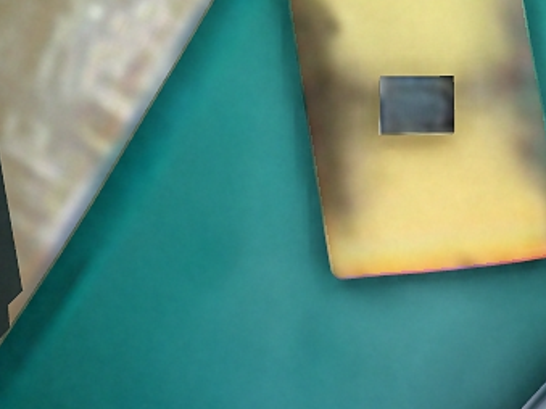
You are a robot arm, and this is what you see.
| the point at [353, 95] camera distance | 17.5 cm |
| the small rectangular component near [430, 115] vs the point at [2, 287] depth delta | 8.7 cm |
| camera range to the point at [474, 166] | 17.3 cm |
